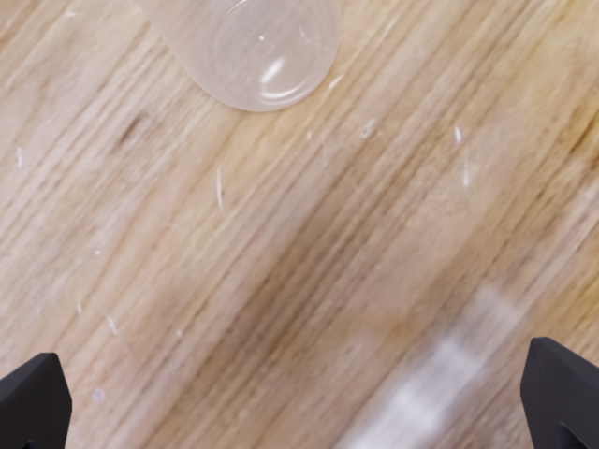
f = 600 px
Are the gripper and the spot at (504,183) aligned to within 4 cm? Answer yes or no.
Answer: no
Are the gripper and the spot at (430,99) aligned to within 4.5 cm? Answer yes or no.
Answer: no
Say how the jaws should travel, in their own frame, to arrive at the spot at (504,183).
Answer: right by 8.2 cm; down by 2.7 cm; forward by 12.2 cm
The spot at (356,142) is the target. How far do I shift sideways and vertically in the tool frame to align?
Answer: right by 2.6 cm; down by 1.7 cm
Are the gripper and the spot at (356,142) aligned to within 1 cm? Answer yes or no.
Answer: no
